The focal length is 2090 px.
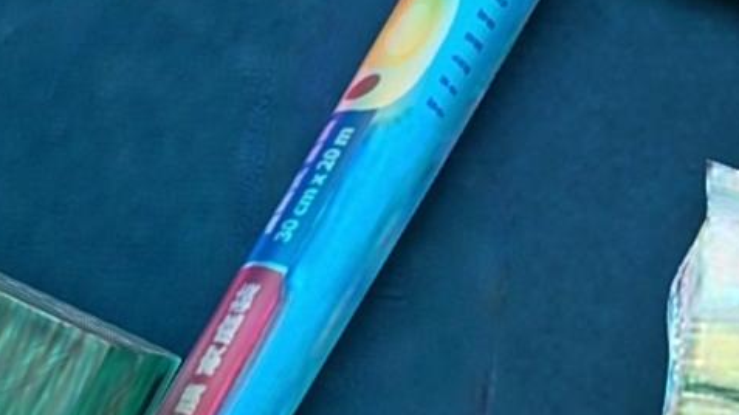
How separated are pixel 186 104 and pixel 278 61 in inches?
1.57

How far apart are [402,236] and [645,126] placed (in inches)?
4.03

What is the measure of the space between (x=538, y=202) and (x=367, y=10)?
10.2cm

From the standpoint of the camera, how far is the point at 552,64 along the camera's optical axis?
2.631 ft

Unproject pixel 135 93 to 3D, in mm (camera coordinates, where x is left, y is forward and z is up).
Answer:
(92, 830, 45)

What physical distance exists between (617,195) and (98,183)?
0.668 ft

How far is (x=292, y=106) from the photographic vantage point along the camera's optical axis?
81.8 centimetres

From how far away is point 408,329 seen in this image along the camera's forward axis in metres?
0.798

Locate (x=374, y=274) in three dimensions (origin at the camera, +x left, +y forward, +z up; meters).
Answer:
(-0.002, 0.779, -0.025)

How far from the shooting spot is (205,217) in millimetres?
818

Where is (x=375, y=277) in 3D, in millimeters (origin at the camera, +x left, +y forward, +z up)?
(-2, 803, -27)

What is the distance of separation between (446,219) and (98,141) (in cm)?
14.2

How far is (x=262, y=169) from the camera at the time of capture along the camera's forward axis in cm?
81.7

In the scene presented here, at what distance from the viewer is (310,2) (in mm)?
822

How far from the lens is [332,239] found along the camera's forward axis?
76.3 cm

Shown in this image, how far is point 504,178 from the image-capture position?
799 mm

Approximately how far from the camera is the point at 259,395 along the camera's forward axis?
763 mm
